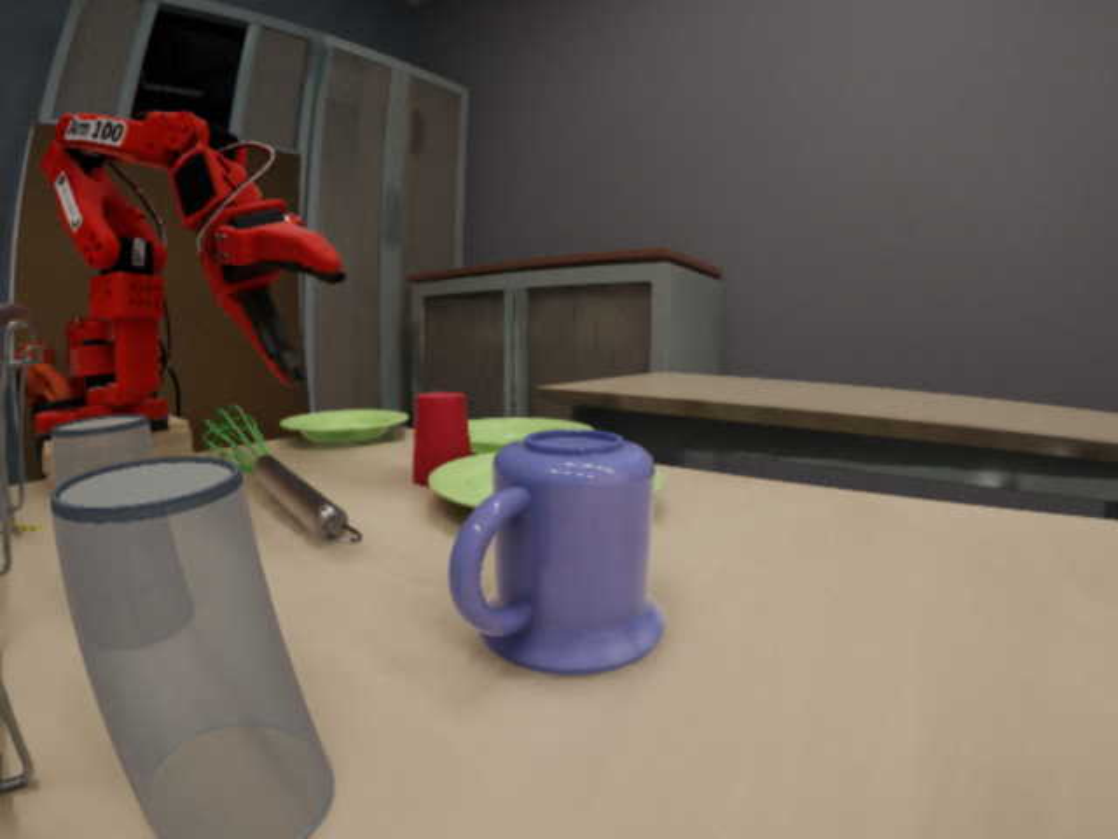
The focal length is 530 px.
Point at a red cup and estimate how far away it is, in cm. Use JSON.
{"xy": [430, 436], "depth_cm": 31.4}
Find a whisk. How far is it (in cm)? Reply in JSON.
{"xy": [332, 526], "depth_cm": 21.7}
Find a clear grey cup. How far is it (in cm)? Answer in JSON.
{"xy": [142, 537], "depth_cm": 5.5}
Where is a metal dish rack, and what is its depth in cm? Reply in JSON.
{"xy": [6, 567], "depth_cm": 10.5}
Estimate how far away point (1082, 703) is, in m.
0.079
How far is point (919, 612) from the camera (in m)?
0.148
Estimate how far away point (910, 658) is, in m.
0.123
